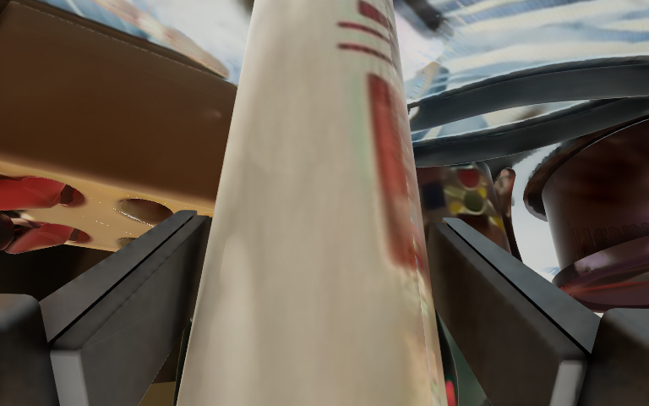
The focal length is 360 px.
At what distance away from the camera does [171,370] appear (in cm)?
27.9

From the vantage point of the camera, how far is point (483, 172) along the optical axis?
0.745 ft

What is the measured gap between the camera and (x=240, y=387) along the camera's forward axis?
5.2 cm

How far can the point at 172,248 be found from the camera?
0.064 metres

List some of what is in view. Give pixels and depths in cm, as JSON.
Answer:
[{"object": "black handled pliers", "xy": [586, 122], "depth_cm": 18.9}]

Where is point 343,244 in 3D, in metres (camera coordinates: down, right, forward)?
(0.007, 0.003, 0.062)

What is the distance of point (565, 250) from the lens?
220mm

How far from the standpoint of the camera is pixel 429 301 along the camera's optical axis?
0.069 metres

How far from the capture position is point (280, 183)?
2.70 inches

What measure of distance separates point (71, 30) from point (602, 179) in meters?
0.277

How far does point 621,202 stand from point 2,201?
0.277 m

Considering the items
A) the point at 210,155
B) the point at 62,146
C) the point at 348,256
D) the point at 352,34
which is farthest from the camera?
the point at 210,155

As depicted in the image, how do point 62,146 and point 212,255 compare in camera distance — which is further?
point 62,146

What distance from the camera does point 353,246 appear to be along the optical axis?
0.204 ft

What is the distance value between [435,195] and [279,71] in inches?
6.09

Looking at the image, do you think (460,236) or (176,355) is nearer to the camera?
(460,236)

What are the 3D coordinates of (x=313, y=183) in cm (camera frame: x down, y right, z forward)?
(-0.4, -0.2, 6.8)

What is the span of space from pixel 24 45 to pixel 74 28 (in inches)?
0.86
